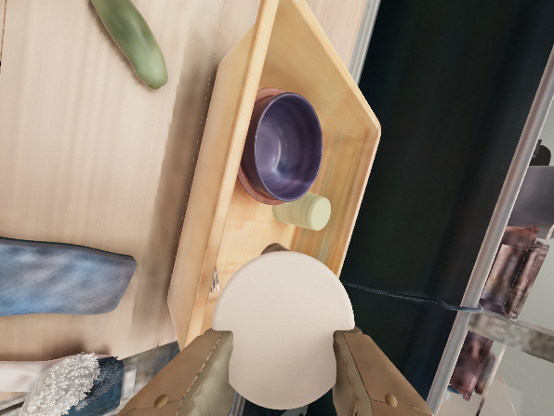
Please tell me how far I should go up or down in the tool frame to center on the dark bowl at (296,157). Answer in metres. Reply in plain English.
Relative to where the jaws point in the wrist view, the dark bowl at (296,157) is 0.047 meters up.

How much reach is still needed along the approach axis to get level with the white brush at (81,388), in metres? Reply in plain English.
The fingertips would draw level with the white brush after a forward move of 0.051 meters.

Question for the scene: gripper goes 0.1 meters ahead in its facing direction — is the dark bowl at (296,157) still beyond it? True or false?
true

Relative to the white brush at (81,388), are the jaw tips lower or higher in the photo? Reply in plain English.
The jaw tips are higher in the photo.

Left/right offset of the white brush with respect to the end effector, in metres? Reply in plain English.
In the left-right direction, the white brush is displaced from the claw by 0.210 meters left.

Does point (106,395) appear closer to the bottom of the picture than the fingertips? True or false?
True.

